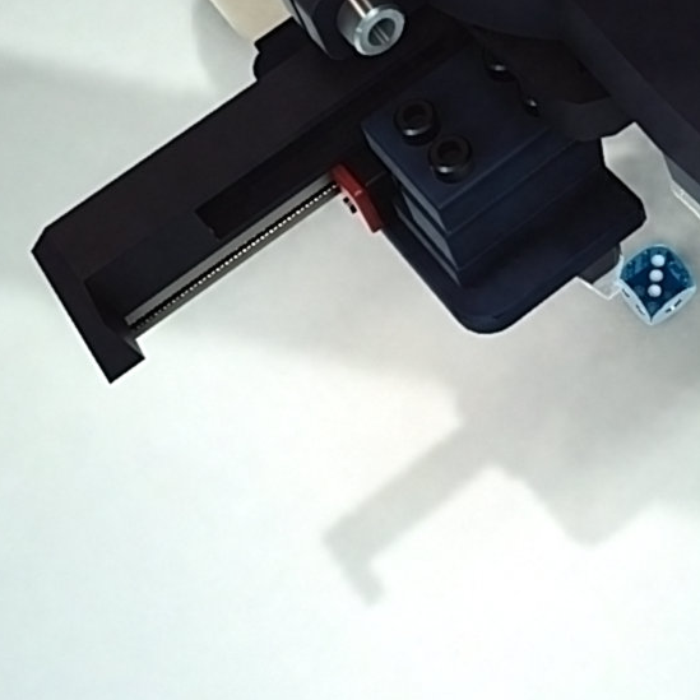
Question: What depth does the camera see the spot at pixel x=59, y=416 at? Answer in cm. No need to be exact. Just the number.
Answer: 26

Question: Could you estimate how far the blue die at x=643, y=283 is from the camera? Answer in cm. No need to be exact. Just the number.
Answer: 23

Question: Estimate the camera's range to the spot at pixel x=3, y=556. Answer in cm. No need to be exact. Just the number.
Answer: 25

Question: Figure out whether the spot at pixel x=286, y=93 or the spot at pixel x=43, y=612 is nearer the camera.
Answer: spot at pixel x=286, y=93

